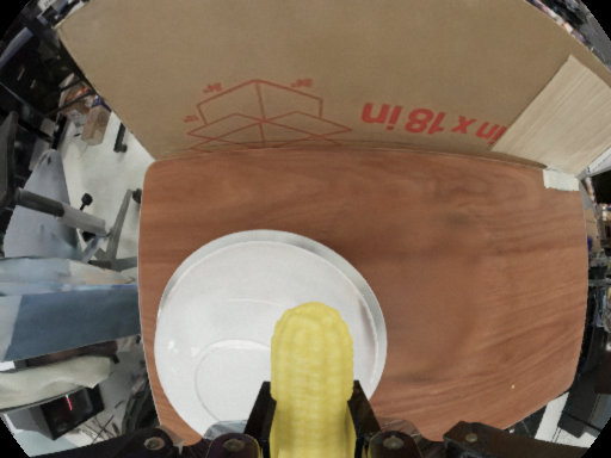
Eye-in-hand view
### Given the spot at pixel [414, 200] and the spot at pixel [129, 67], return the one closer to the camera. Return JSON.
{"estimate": "spot at pixel [129, 67]"}

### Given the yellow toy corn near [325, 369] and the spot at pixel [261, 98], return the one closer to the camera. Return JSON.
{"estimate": "yellow toy corn near [325, 369]"}

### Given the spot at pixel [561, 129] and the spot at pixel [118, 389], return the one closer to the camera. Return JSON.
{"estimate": "spot at pixel [561, 129]"}

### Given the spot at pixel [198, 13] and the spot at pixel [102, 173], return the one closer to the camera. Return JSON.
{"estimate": "spot at pixel [198, 13]"}

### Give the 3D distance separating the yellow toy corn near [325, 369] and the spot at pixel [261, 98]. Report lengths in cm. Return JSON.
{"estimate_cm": 18.2}

